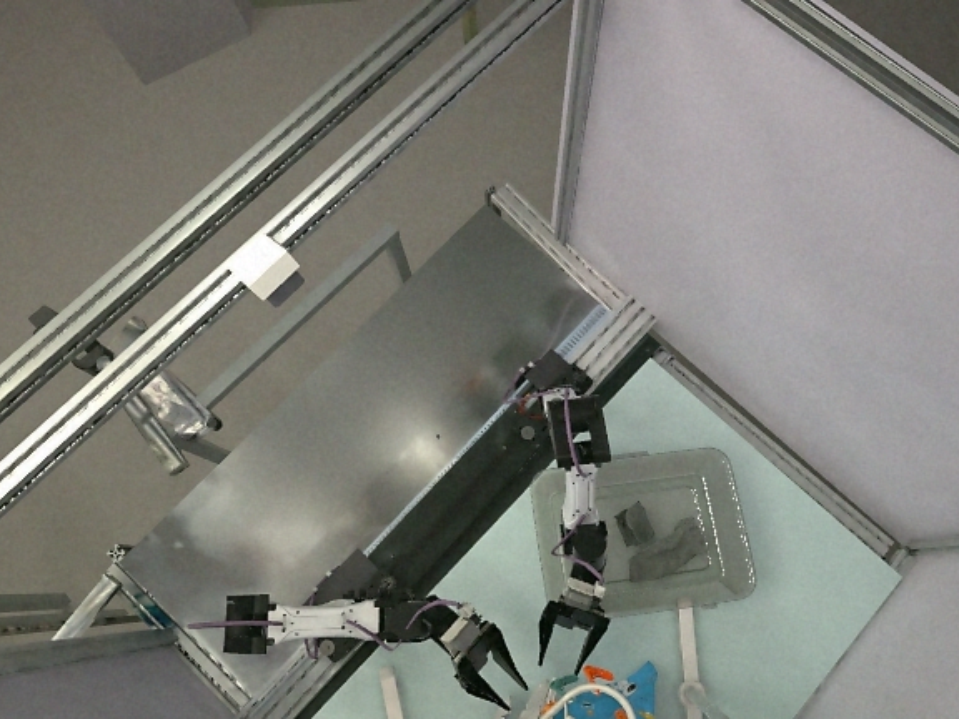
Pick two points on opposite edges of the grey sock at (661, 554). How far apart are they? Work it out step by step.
Actual size ≈ 17.6 cm
Edges: (629, 574), (700, 531)
Apparent size = √((700 − 629)² + (574 − 531)²) = 83 px
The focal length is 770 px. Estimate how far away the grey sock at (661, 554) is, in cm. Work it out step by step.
Depth = focal length × actual size / apparent size = 770 × 17.6 / 83 = 163.3 cm
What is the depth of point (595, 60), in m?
1.210
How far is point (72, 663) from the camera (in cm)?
123.6
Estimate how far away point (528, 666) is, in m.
1.577
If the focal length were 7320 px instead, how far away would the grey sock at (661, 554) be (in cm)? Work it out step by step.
Depth = focal length × actual size / apparent size = 7320 × 17.6 / 83 = 1552.2 cm
